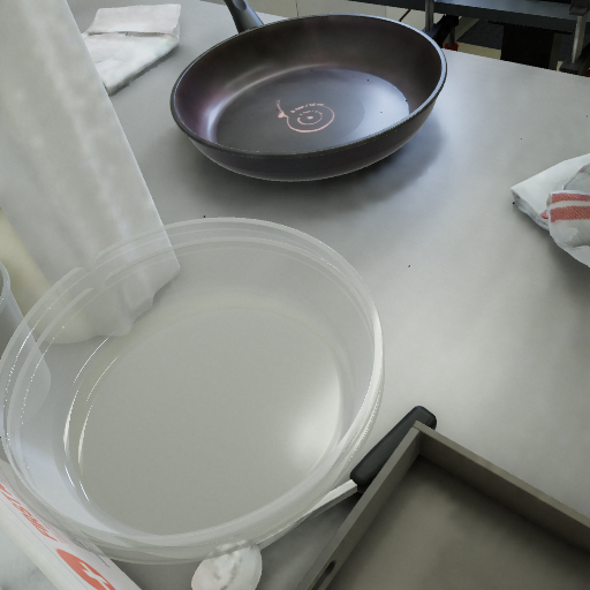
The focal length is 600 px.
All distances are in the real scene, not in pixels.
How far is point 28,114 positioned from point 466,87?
0.521m

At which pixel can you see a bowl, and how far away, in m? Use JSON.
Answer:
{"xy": [225, 388], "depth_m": 0.443}

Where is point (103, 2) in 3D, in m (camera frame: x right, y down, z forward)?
(-0.345, -0.525, 1.071)

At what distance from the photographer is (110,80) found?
0.819m

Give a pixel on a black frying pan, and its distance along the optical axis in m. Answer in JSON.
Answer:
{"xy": [324, 118], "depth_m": 0.705}

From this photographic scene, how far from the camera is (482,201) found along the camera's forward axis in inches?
22.59

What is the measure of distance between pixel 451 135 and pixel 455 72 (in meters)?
0.138

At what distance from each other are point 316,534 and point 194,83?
56.0 cm

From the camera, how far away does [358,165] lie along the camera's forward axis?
605 millimetres

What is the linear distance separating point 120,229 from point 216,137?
275 millimetres

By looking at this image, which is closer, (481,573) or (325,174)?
(481,573)

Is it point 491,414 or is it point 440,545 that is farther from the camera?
point 491,414

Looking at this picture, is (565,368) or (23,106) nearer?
(23,106)

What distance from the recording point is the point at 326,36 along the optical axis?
0.785m

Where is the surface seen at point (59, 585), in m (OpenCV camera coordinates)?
(-0.100, 0.123, 0.253)

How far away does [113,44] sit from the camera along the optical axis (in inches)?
34.81

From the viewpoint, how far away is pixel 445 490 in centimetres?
38.5

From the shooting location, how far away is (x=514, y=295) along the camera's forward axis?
0.491 meters

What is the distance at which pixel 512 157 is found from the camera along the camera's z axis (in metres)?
0.612
